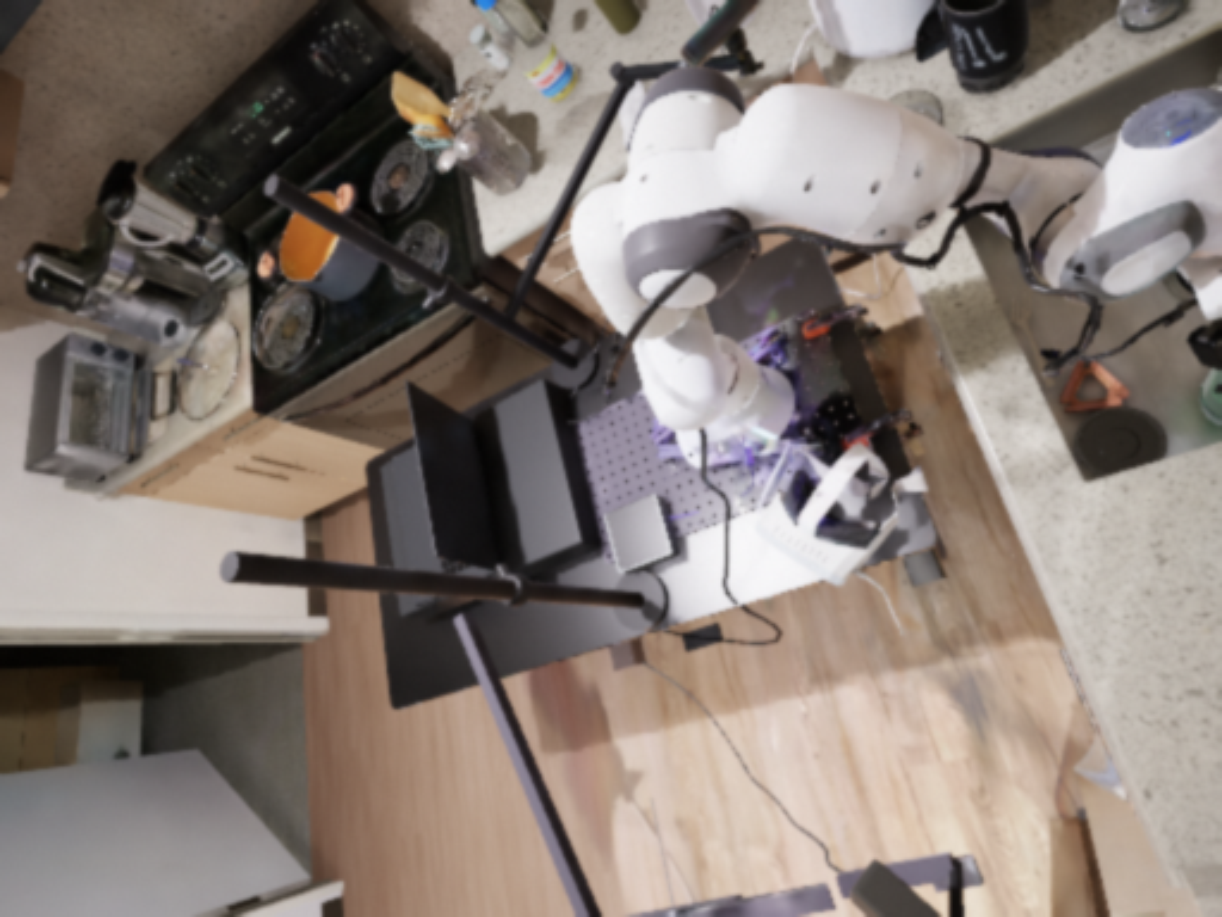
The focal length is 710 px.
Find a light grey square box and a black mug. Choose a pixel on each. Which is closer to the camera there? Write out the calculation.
Light grey square box: pixel (650, 533), depth: about 128.1 cm
Black mug: pixel (994, 65), depth: about 100.2 cm
Depths: 100.2 < 128.1
Answer: black mug
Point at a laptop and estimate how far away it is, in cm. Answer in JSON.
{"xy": [454, 533], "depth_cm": 126.1}
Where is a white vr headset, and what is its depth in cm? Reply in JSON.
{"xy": [826, 540], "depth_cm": 108.9}
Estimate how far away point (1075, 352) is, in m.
0.747
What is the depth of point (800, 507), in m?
1.108
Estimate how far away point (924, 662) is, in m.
1.716
